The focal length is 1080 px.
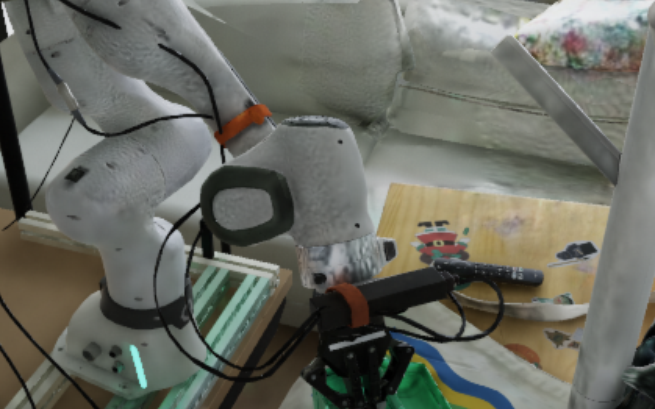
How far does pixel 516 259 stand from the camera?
154.3 centimetres

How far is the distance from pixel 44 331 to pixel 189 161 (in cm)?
47.8

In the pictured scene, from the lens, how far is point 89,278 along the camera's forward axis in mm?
1861

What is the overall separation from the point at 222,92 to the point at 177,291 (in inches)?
15.18

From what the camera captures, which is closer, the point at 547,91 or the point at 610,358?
the point at 547,91

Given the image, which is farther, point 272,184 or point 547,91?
point 272,184

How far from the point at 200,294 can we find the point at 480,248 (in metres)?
0.484

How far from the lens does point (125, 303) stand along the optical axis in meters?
1.514

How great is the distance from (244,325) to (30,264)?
416 millimetres

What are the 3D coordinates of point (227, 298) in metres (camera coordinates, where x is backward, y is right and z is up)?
(-1.814, -0.165, -0.158)

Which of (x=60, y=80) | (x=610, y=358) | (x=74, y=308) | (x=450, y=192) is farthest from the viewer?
(x=74, y=308)

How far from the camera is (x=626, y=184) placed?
0.634 meters

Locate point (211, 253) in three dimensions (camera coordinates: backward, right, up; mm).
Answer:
(-1822, -191, -82)

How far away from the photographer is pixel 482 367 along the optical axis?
4.445 feet

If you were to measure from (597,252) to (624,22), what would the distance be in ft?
4.305

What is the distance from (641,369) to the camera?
28.08 inches

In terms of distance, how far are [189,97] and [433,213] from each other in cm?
51.8

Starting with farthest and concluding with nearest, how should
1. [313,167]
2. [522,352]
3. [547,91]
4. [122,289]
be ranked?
[122,289] → [522,352] → [313,167] → [547,91]

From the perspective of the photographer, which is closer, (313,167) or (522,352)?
(313,167)

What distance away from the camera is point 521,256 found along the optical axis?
5.081 ft

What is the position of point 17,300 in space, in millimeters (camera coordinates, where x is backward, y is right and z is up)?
(-1816, -503, -157)

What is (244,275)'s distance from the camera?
1.803 meters

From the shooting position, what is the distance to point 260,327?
69.61 inches
